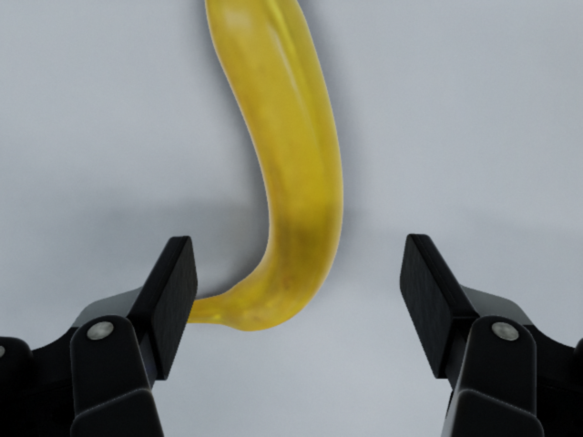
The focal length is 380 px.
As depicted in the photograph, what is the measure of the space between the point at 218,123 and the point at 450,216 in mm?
128

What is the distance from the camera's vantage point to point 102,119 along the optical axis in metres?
0.177

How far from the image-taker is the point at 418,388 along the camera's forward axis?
26.3cm

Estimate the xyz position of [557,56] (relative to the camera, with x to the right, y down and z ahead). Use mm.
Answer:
(114, -69, 161)

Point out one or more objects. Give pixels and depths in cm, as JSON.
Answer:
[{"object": "yellow banana", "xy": [253, 62], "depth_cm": 13.2}]

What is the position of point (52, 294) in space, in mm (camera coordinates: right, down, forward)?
(-145, 46, 228)

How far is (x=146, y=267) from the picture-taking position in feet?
0.713

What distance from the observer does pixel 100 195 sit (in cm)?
19.6

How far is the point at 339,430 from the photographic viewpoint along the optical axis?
28.7cm

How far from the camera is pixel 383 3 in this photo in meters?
0.153

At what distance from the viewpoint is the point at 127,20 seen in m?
0.157

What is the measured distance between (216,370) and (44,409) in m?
0.197

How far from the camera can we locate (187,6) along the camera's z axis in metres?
0.155

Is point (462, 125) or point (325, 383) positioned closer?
point (462, 125)

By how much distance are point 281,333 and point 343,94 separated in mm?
151

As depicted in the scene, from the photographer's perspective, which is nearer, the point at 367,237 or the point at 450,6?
the point at 450,6

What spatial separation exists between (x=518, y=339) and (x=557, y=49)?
0.475 feet

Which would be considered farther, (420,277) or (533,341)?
(420,277)
